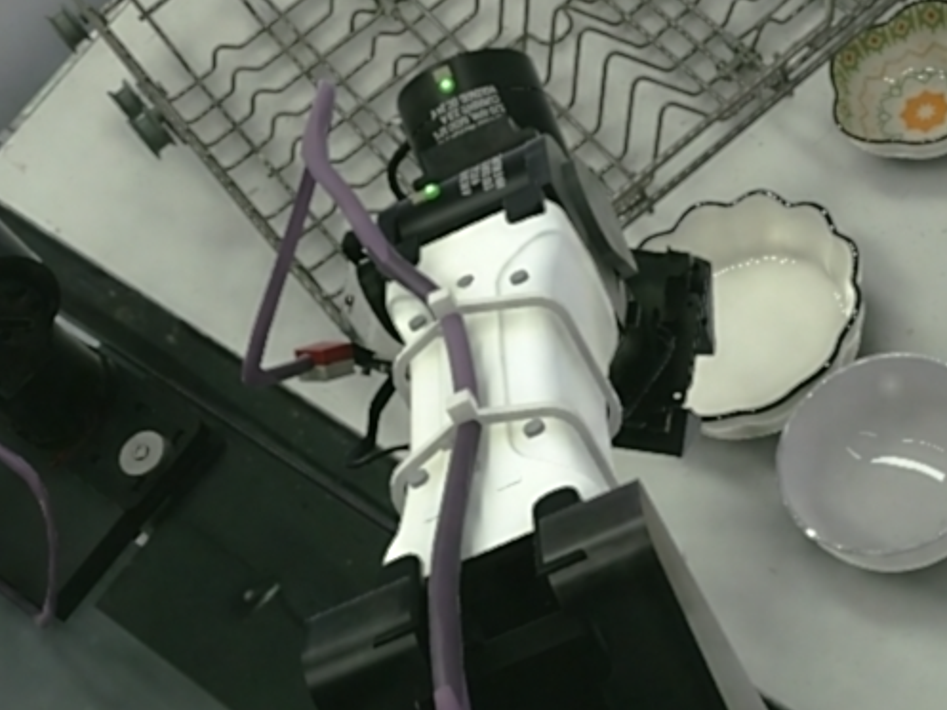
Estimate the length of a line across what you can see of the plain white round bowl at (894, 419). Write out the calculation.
Actual size ≈ 11.3 cm
Opposite edges: (888, 354), (888, 571)
Size in pixels = 571 - 354 = 217 px
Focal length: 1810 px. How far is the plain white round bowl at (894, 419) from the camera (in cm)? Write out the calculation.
Depth = focal length · actual size / size in pixels = 1810 · 11.3 / 217 = 94.3 cm
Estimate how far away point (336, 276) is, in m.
1.106
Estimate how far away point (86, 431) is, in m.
1.080
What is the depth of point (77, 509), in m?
1.063
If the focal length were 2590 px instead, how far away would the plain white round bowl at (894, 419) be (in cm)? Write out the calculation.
Depth = focal length · actual size / size in pixels = 2590 · 11.3 / 217 = 134.9 cm
